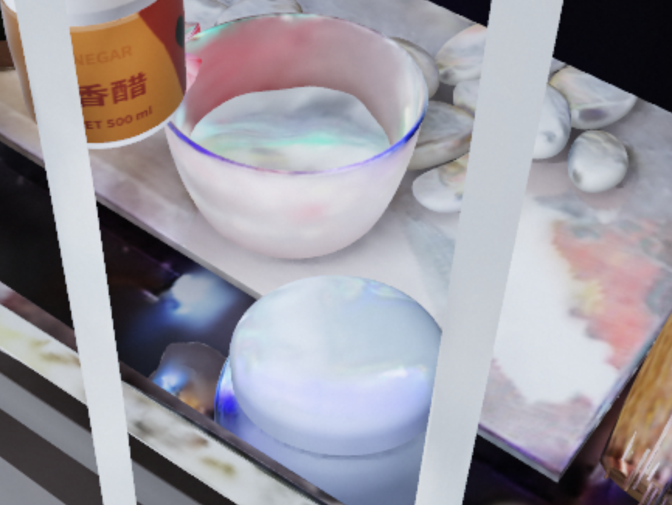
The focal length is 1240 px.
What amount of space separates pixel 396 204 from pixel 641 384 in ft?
0.69

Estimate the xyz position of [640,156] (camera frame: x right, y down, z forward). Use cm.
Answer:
(21.4, -6.8, 86.9)

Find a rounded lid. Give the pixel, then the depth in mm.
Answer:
(349,351), 606 mm

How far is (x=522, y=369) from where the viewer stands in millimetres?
733

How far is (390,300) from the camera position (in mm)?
630

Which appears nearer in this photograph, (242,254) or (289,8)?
(242,254)

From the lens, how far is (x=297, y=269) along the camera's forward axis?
782mm

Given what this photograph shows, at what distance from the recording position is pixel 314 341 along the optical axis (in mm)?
609

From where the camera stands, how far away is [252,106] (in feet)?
2.69

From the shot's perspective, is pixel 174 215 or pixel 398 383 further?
pixel 174 215

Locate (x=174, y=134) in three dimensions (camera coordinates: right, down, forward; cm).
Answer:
(-9.3, -6.8, 72.1)

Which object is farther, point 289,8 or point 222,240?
point 289,8

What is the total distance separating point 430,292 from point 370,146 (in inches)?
4.09

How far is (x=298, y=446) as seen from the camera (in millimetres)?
587

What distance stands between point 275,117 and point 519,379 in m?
0.24

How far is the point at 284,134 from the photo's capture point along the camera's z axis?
2.656ft

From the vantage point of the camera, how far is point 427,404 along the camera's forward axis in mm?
592

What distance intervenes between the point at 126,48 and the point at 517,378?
0.995ft
